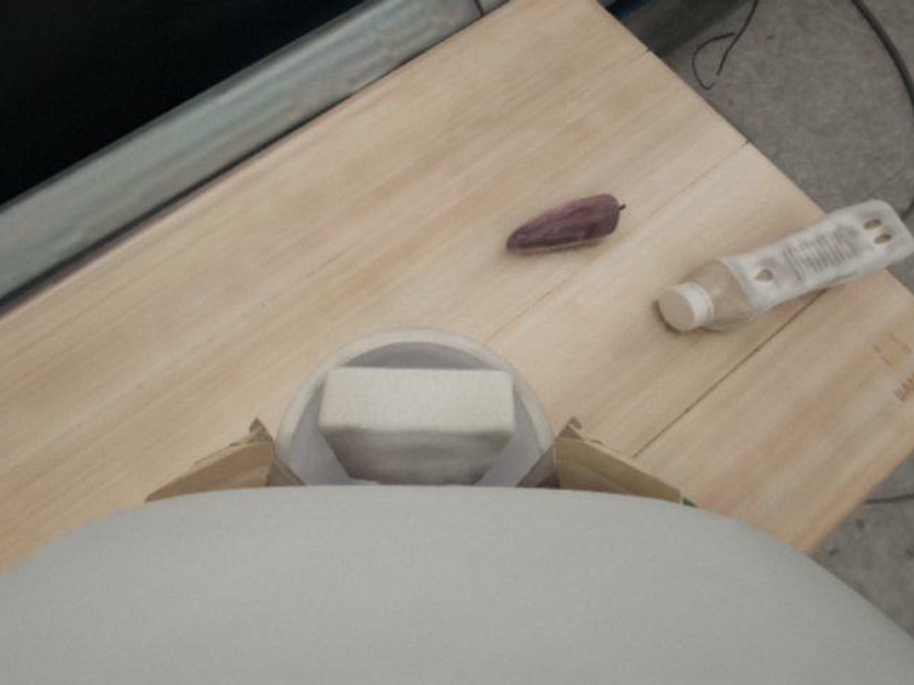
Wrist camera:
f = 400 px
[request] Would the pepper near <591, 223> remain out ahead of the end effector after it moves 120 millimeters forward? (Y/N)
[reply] Y
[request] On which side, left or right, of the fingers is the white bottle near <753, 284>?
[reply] Going by the photo, right.
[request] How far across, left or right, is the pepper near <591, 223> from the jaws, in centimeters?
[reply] Estimate: 15.9 centimeters to the right.
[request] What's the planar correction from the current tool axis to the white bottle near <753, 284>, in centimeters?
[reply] Go 27.3 centimeters to the right and 9.1 centimeters up.
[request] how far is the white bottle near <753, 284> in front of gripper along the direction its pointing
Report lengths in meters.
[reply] Still 0.156 meters.
